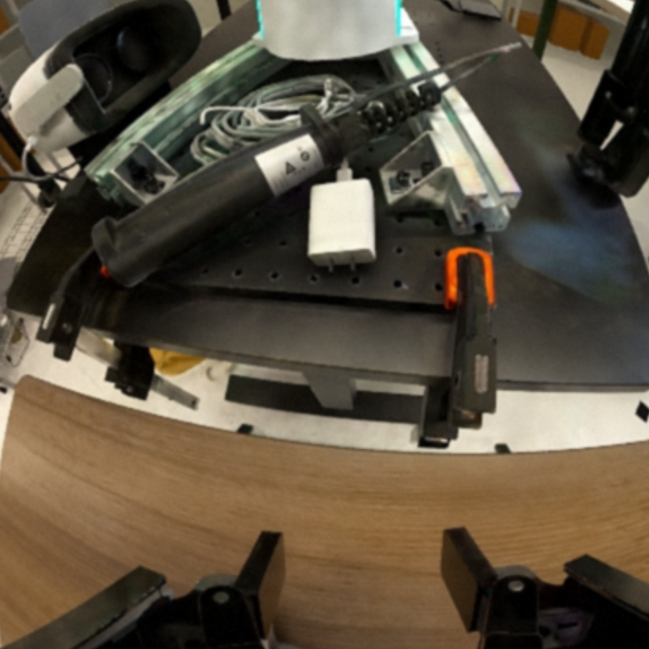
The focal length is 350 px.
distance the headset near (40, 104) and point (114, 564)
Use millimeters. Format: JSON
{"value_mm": 331}
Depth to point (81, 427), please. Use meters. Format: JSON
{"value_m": 0.206}
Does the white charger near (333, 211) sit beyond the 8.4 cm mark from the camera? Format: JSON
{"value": true}
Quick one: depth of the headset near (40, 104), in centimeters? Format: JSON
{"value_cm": 16.8}
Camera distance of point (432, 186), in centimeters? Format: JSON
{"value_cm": 20.3}
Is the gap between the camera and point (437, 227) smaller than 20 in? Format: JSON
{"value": true}
